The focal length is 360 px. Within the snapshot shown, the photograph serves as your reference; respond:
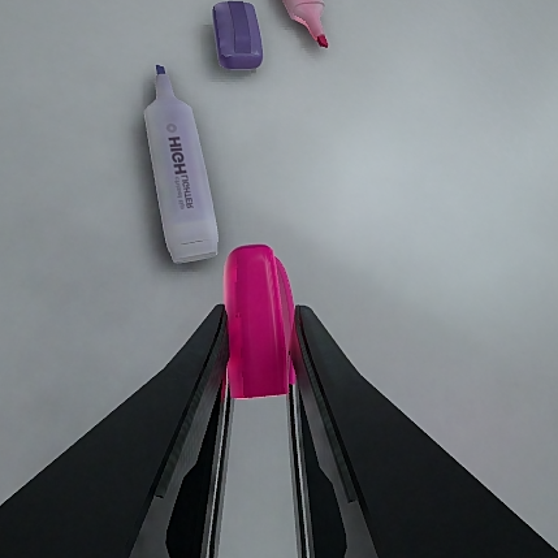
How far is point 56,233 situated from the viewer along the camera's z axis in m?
0.16

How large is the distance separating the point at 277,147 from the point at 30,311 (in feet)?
0.47

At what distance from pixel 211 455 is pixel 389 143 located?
0.20 meters

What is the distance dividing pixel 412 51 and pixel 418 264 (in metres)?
0.15

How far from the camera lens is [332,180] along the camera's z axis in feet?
0.65

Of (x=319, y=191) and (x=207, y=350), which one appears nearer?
(x=207, y=350)

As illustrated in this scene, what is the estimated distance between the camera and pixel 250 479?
0.525 feet

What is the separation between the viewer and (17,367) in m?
0.14

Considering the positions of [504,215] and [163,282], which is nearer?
[163,282]

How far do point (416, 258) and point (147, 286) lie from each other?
0.465 ft

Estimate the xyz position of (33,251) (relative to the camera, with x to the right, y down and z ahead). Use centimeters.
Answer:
(-10.8, -1.3, 15.3)

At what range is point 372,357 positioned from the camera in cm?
18.4

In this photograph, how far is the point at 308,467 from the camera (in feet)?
0.28

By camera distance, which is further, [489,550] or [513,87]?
[513,87]

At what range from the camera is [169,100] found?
0.17 meters

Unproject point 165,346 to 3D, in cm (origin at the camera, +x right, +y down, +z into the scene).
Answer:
(-5.0, 2.8, 16.0)

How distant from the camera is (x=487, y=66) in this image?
0.25 metres
